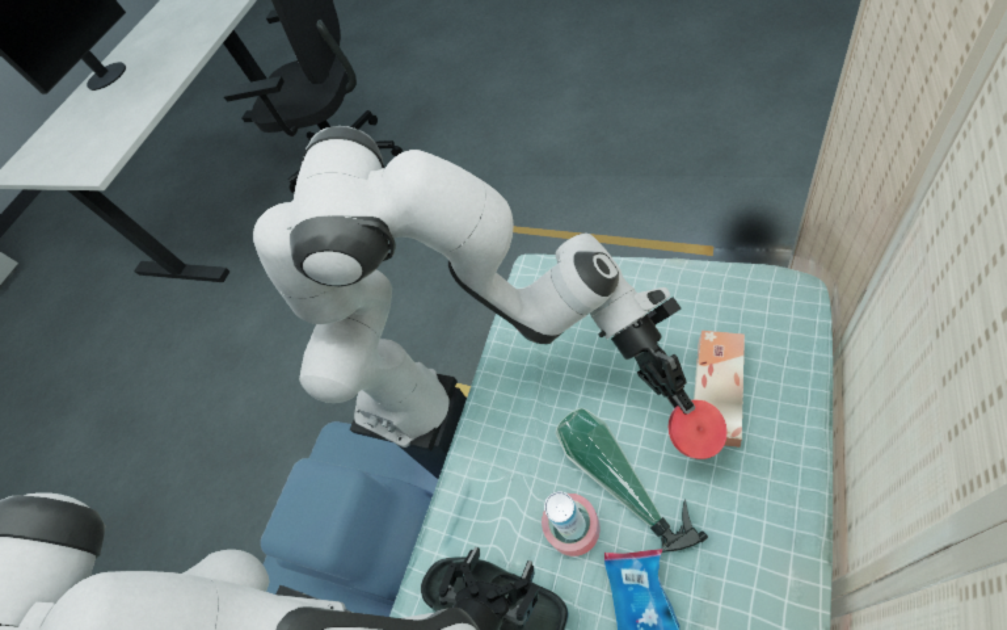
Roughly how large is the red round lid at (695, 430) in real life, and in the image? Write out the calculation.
Real size ≈ 10.0 cm
Edge pixels: (671, 439), (725, 420)
Size in the image = √((725 - 671)² + (439 - 420)²) = 57 px
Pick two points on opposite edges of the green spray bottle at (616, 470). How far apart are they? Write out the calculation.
Real size ≈ 23.7 cm
Edge pixels: (564, 417), (659, 513)
Size in the image = √((659 - 564)² + (513 - 417)²) = 135 px
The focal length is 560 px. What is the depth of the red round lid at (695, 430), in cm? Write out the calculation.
Distance from the camera = focal length × real size / size in the image = 560 × 10.0 / 57 = 98.2 cm
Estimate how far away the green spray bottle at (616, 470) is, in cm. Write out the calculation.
Distance from the camera = focal length × real size / size in the image = 560 × 23.7 / 135 = 98.3 cm
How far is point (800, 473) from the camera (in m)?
0.997
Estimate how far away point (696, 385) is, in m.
1.083
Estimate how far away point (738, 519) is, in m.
0.982
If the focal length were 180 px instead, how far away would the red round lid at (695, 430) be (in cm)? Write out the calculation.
Distance from the camera = focal length × real size / size in the image = 180 × 10.0 / 57 = 31.6 cm
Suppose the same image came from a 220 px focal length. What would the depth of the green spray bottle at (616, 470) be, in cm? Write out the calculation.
Distance from the camera = focal length × real size / size in the image = 220 × 23.7 / 135 = 38.6 cm
